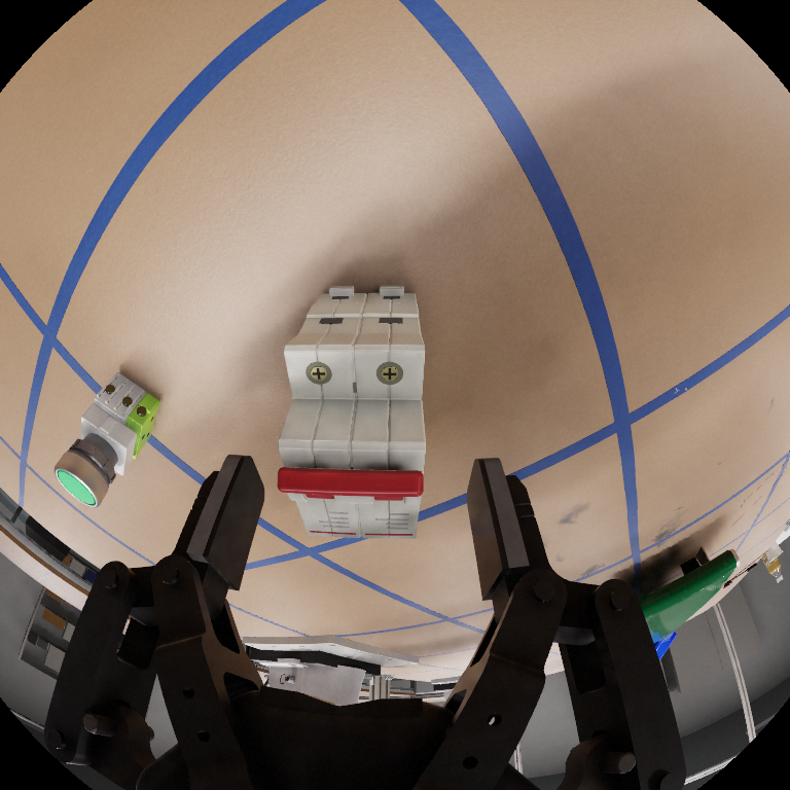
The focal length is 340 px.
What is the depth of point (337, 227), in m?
0.109
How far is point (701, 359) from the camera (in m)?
0.137
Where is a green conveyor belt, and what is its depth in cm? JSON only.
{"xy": [666, 600], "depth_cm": 24.0}
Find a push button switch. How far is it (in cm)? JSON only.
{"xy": [117, 418], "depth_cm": 13.1}
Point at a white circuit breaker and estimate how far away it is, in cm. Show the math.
Pixel: (351, 378)
Edge pixels: (288, 410), (422, 413)
Span in pixels = sqrt((422 - 288)^2 + (413 - 410)^2) = 134 px
Physical span: about 3.5 cm
Depth = focal length * physical span / span in pixels = 340 * 3.5 / 134 = 8.9 cm
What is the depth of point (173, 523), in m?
0.234
